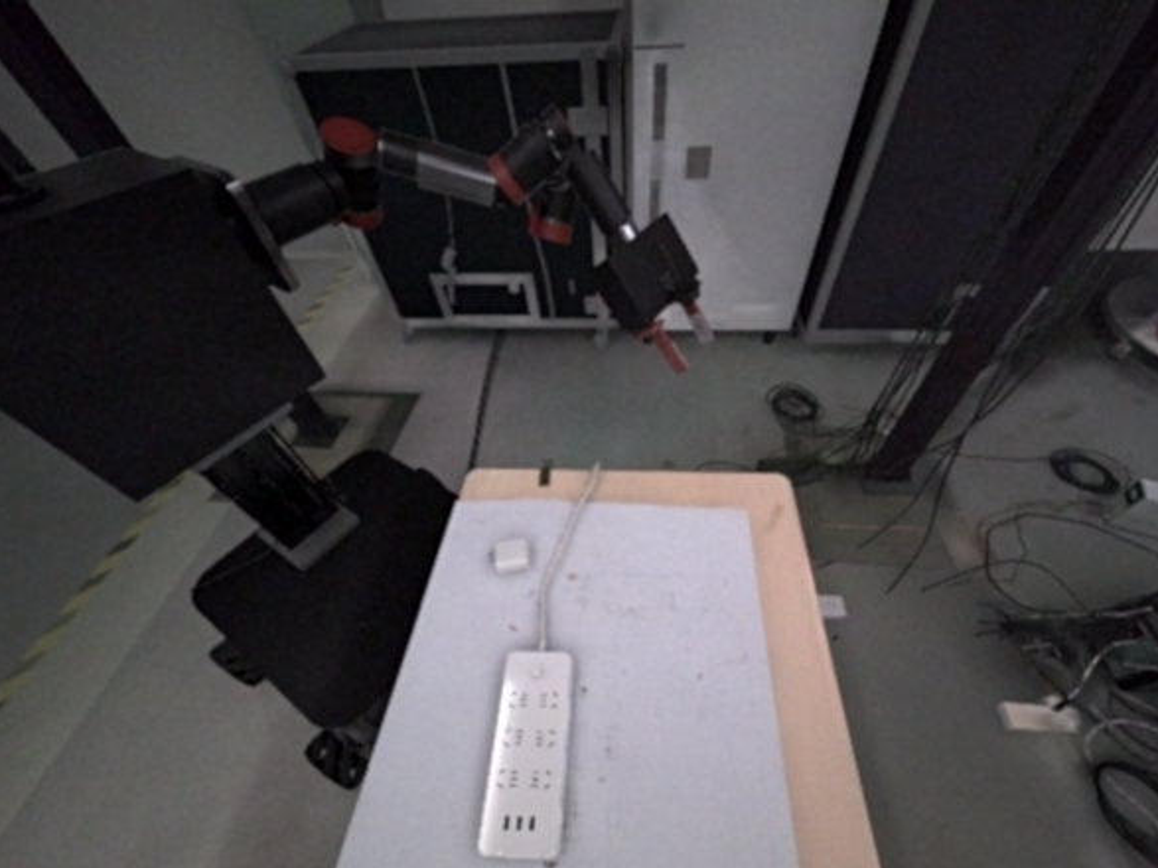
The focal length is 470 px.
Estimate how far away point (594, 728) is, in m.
0.591
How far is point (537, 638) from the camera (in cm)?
66.6
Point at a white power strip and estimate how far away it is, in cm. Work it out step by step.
Position in the image: (541, 693)
Edges: (493, 746), (565, 753)
Apparent size = sqrt((565 - 493)^2 + (753 - 746)^2) = 72 px
Physical size: about 8.8 cm
Depth = focal length * physical size / apparent size = 470 * 8.8 / 72 = 57.4 cm
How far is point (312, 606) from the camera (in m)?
1.056
